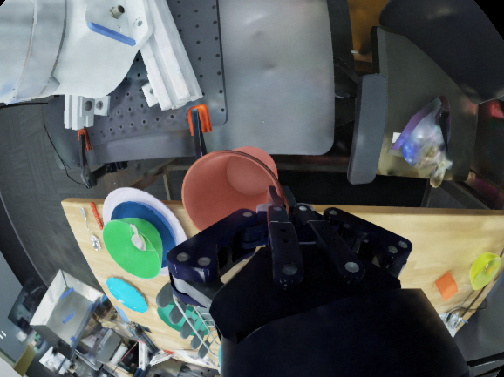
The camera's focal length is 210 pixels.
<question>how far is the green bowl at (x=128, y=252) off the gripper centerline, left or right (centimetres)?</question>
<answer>29.9 cm to the left to line up with the green bowl at (x=128, y=252).</answer>
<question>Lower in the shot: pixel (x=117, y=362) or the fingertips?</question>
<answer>In the shot, pixel (x=117, y=362) appears lower than the fingertips.</answer>
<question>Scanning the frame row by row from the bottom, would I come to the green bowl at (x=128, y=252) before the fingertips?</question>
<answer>Yes.</answer>
